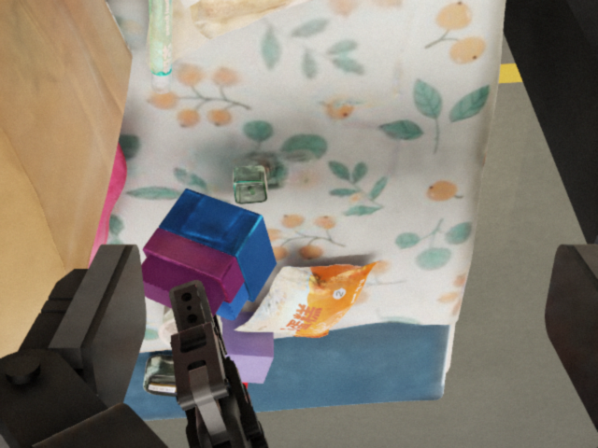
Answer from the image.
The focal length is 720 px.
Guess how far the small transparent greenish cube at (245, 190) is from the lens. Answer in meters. Approximately 0.551 m.
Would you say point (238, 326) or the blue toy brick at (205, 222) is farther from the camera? That's point (238, 326).
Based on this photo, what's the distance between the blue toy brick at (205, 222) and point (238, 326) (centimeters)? About 23.2 cm apart.
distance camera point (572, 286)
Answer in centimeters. Roughly 13.9 cm from the viewpoint.
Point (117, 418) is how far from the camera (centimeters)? It's roughly 9.0 cm from the lens.
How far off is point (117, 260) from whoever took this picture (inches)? Roughly 5.4 in from the viewpoint.
